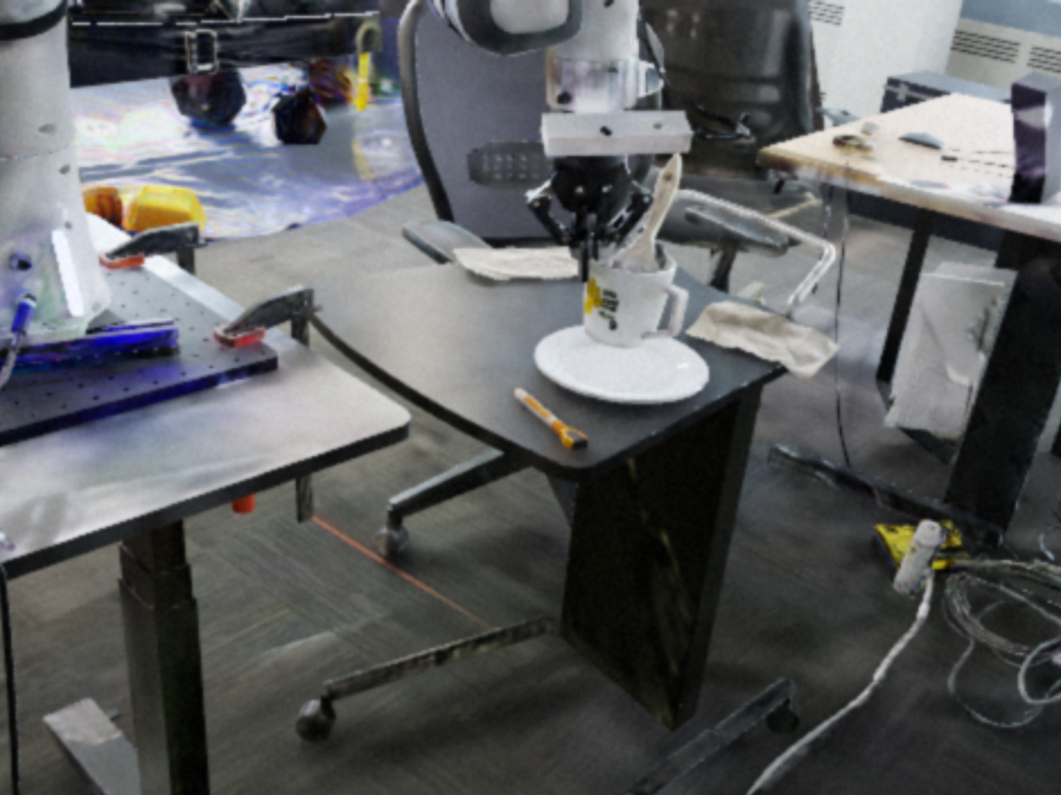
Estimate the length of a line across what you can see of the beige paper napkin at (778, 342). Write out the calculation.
True size ≈ 15.9 cm
Edge pixels: (702, 312), (826, 361)
Apparent size = sqrt((826 - 702)^2 + (361 - 312)^2) = 133 px
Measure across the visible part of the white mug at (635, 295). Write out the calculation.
True size ≈ 11.0 cm
Edge pixels: (584, 295), (687, 295)
Apparent size = 687 - 584 = 103 px
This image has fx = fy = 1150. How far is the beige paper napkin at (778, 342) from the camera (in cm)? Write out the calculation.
Distance = focal length * true size / apparent size = 1150 * 15.9 / 133 = 137.5 cm
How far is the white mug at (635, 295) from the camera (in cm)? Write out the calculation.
Distance = focal length * true size / apparent size = 1150 * 11.0 / 103 = 122.8 cm
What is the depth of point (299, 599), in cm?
197.5
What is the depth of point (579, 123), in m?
1.04
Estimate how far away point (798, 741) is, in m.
1.79
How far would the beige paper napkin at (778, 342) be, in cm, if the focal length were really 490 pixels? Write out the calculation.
Distance = focal length * true size / apparent size = 490 * 15.9 / 133 = 58.6 cm
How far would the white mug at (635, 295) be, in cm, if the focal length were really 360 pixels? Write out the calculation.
Distance = focal length * true size / apparent size = 360 * 11.0 / 103 = 38.4 cm
